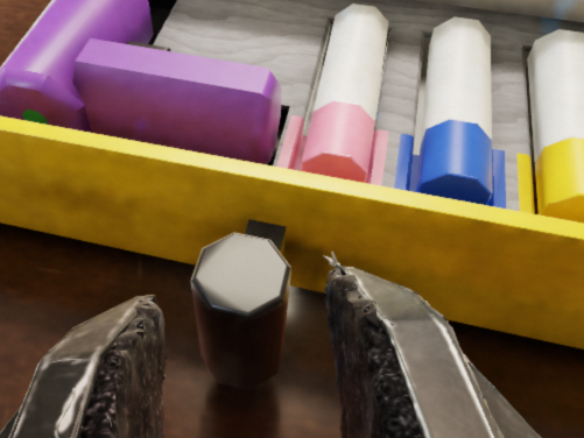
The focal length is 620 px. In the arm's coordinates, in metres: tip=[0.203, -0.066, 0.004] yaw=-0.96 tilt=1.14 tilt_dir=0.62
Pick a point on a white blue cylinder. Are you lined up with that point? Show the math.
White blue cylinder: pixel (466, 97)
Spot straight below the gripper: (248, 365)
Error right in the image ~ 0.056 m
Error up in the image ~ 0.064 m
Image right, in the arm's axes = (cos(yaw), sin(yaw)) = (cos(-0.96), sin(-0.96)) = (0.574, -0.819)
Image up, in the arm's axes = (-sin(yaw), cos(yaw)) = (0.819, 0.574)
Move = error right * image right + error up * image up = 0.056 * (0.574, -0.819) + 0.064 * (0.819, 0.574) = (0.085, -0.009) m
New position = tip + move = (0.203, -0.066) + (0.085, -0.009) = (0.288, -0.075) m
Length of the move = sqrt(0.085**2 + (-0.009)**2) = 0.085 m
Lined up (within 0.02 m)? 0.085 >= 0.02, so no
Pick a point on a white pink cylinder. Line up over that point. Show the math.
White pink cylinder: pixel (346, 56)
Spot straight below the gripper: (248, 365)
Error right in the image ~ 0.027 m
Error up in the image ~ 0.081 m
Image right, in the arm's axes = (cos(yaw), sin(yaw)) = (cos(-0.96), sin(-0.96)) = (0.574, -0.819)
Image up, in the arm's axes = (-sin(yaw), cos(yaw)) = (0.819, 0.574)
Move = error right * image right + error up * image up = 0.027 * (0.574, -0.819) + 0.081 * (0.819, 0.574) = (0.082, 0.024) m
New position = tip + move = (0.203, -0.066) + (0.082, 0.024) = (0.285, -0.042) m
Length of the move = sqrt(0.082**2 + 0.024**2) = 0.085 m
Lined up before moving (within 0.02 m)? 0.085 >= 0.02, so no
